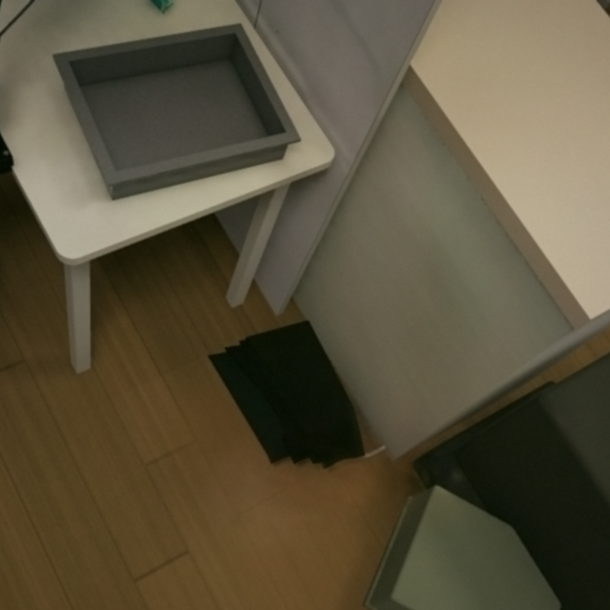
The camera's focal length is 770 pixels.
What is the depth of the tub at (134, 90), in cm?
150.1
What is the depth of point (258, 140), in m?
1.458
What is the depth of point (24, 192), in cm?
138.8
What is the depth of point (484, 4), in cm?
154.5
